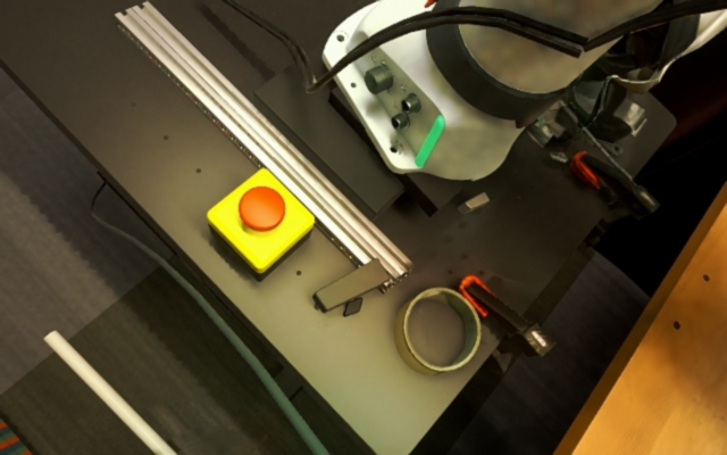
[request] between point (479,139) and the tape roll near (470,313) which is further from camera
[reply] tape roll near (470,313)
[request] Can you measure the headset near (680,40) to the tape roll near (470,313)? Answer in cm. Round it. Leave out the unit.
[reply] 37
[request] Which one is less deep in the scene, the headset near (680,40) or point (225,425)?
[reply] headset near (680,40)
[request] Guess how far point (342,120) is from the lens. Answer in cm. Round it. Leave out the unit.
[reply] 49
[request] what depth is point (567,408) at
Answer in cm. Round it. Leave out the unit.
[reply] 138
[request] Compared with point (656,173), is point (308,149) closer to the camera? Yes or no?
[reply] yes
